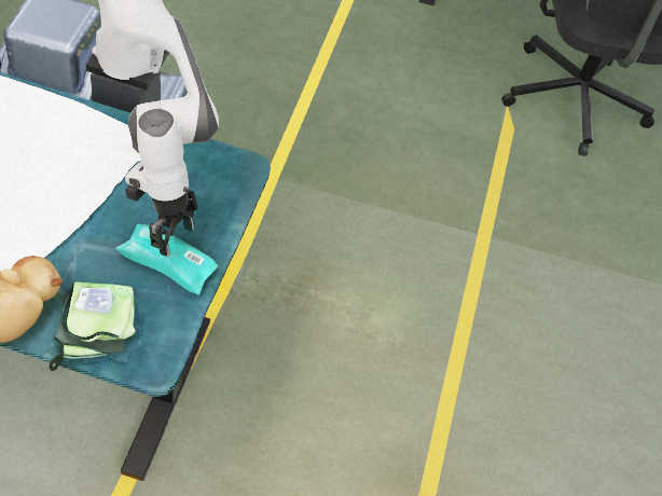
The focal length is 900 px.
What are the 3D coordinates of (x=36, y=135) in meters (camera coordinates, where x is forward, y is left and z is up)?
(2.244, 0.731, 0.279)

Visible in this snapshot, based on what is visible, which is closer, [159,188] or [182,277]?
[159,188]

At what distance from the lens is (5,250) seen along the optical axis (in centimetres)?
203.7

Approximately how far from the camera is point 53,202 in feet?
7.012

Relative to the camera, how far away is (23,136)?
7.340 feet

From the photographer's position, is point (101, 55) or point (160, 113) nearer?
point (160, 113)

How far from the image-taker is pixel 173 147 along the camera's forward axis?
5.871 ft

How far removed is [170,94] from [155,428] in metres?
1.061

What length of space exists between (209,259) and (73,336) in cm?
34.6

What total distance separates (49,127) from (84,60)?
1.139ft

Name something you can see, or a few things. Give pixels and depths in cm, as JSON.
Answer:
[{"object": "green cloth pouch", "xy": [81, 332], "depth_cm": 193.3}, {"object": "brown plush animal", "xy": [3, 322], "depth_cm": 183.5}, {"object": "teal wet wipes pack", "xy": [191, 260], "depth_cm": 204.6}]

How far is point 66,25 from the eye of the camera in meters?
2.476

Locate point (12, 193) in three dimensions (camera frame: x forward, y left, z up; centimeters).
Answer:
(213.3, 75.0, 12.8)

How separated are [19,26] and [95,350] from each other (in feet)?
3.376

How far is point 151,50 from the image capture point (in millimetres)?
2399

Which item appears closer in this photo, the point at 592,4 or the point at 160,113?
the point at 160,113

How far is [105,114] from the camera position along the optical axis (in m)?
2.318

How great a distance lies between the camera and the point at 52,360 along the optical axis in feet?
6.205
